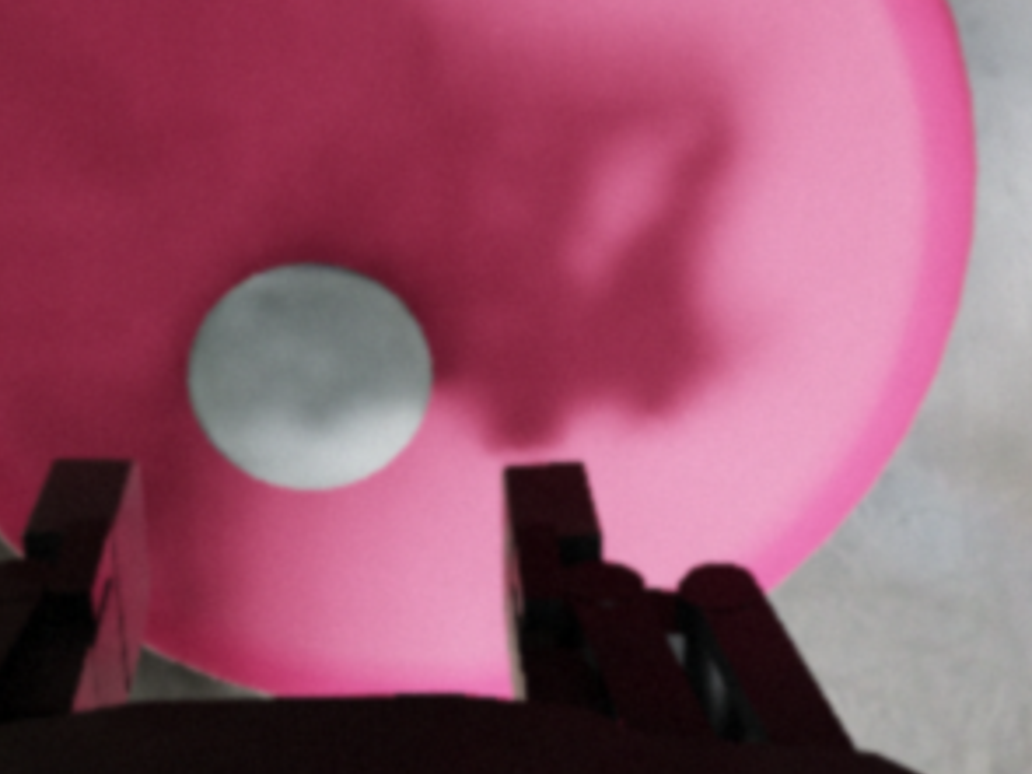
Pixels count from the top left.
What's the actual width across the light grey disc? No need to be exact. The light grey disc: about 0.03 m.
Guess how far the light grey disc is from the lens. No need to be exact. The camera is 0.23 m from the light grey disc.
